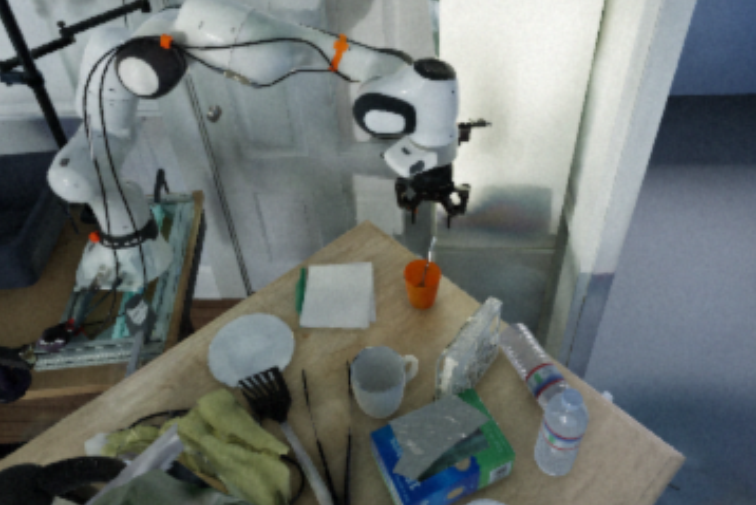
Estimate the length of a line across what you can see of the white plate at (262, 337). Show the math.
Real span ≈ 17.3 cm
Opposite edges: (212, 373), (289, 325)
Apparent span = √((289 - 212)² + (373 - 325)²) = 91 px
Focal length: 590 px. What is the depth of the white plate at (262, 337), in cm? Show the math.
Distance from the camera = focal length · real span / apparent span = 590 · 17.3 / 91 = 112.2 cm
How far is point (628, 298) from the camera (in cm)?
233.6
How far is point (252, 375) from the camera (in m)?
1.150
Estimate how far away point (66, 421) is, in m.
1.108
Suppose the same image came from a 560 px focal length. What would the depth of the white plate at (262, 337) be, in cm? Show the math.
Distance from the camera = focal length · real span / apparent span = 560 · 17.3 / 91 = 106.5 cm
